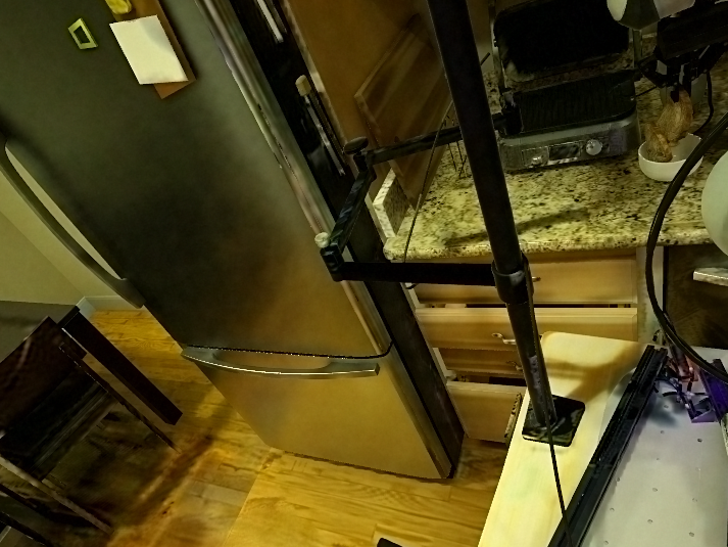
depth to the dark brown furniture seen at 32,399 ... 1.66 m
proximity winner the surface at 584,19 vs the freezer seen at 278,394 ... The surface at 584,19
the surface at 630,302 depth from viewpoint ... 1.04 m
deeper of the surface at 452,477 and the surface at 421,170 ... The surface at 452,477
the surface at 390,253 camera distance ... 1.14 m
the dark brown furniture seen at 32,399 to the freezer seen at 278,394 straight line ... 0.87 m
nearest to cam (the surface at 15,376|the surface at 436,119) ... The surface at 436,119
